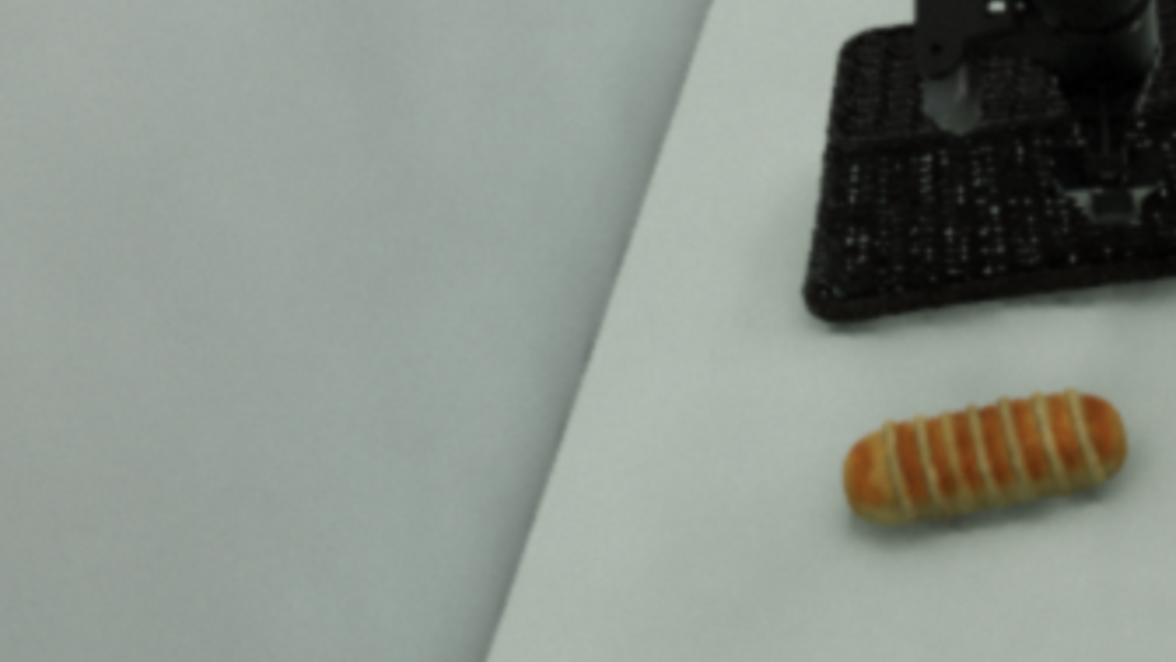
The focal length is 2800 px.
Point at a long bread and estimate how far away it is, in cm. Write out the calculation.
Pixel: (922, 478)
Edge pixels: (844, 481), (1123, 430)
Span in pixels = √((1123 - 844)² + (481 - 430)²) = 284 px
Actual span ≈ 14.7 cm
Depth = focal length · actual span / span in pixels = 2800 · 14.7 / 284 = 144.9 cm
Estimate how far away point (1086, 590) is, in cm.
138.5
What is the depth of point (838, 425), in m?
1.537
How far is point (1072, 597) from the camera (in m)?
1.383
